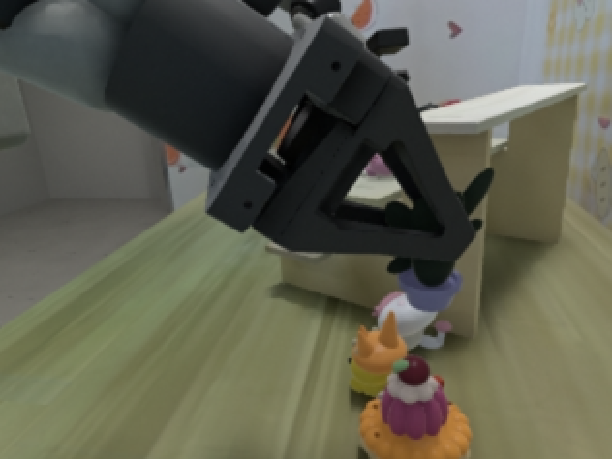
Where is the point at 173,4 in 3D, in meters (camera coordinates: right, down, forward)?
(-0.040, -0.067, 0.140)

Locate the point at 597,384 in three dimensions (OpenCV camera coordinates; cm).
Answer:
(18.5, 10.0, 31.3)

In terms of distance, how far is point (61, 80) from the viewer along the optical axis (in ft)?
0.502

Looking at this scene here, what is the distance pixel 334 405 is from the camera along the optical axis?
0.301m

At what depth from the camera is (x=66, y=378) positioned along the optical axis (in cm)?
34.0

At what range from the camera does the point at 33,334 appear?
1.335 ft

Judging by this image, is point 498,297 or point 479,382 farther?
point 498,297

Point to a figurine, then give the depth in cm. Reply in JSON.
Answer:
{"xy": [417, 434], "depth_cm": 23.4}

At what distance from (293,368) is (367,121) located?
0.235m

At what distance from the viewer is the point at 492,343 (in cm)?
36.1

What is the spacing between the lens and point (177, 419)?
29.4 centimetres

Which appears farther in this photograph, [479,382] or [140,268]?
[140,268]

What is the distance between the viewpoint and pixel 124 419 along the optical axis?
0.295 m

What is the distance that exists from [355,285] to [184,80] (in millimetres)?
309

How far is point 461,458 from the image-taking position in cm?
23.8

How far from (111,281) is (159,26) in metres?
0.429

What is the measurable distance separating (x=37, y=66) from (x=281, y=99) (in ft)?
0.300

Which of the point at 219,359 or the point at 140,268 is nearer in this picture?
the point at 219,359
